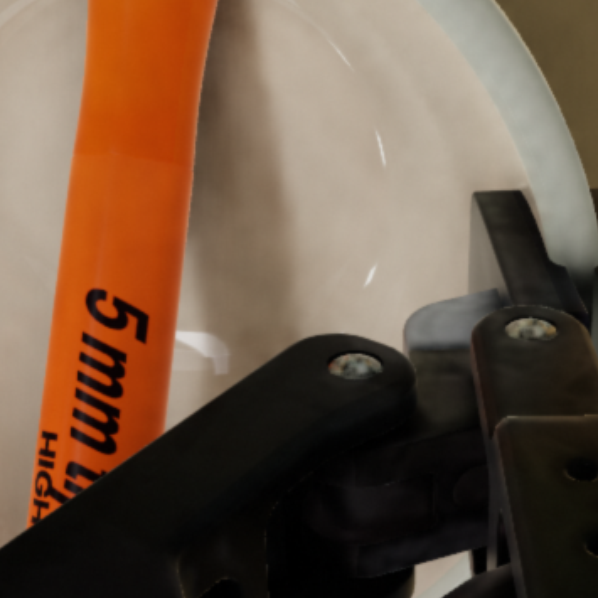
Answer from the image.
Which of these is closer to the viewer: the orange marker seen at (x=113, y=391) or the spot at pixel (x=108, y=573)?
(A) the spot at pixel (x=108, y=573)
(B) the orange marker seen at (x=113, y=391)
A
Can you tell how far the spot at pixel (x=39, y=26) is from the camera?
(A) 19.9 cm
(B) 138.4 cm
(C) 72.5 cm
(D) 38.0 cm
A
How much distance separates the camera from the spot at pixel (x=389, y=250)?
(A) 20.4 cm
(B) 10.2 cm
A
